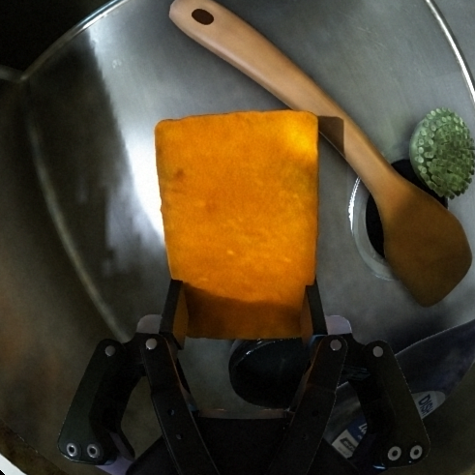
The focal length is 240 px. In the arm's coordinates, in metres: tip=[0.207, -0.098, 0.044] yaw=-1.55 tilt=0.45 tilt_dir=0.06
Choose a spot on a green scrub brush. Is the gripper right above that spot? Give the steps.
Green scrub brush: at (431, 143)
Going straight down, the gripper lands at: (245, 252)
Gap right in the image ≈ 0.125 m
Gap up in the image ≈ 0.081 m
Image right, in the arm's axes = (cos(yaw), sin(yaw)) = (cos(-1.55), sin(-1.55)) = (0.021, -1.000)
Image up, in the arm's axes = (-sin(yaw), cos(yaw)) = (1.000, 0.021)
Move = gap right × image right + gap up × image up = 0.125 × (0.021, -1.000) + 0.081 × (1.000, 0.021) = (0.084, -0.123) m
New position = tip + move = (0.207, -0.098) + (0.084, -0.123) = (0.291, -0.221) m
Length of the move = √(0.084² + (-0.123)²) = 0.149 m
Lined up (within 0.02 m)? 0.149 ≥ 0.02, so no
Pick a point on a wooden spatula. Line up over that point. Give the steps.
Wooden spatula: at (429, 268)
Going straight down, the gripper lands at: (245, 252)
Gap right in the image ≈ 0.156 m
Gap up in the image ≈ -0.016 m
Image right, in the arm's axes = (cos(yaw), sin(yaw)) = (cos(-1.55), sin(-1.55)) = (0.021, -1.000)
Image up, in the arm's axes = (-sin(yaw), cos(yaw)) = (1.000, 0.021)
Move = gap right × image right + gap up × image up = 0.156 × (0.021, -1.000) + (-0.016) × (1.000, 0.021) = (-0.013, -0.156) m
New position = tip + move = (0.207, -0.098) + (-0.013, -0.156) = (0.194, -0.254) m
Length of the move = √((-0.013)² + (-0.156)²) = 0.157 m
Lined up before moving (within 0.02 m)? 0.157 ≥ 0.02, so no
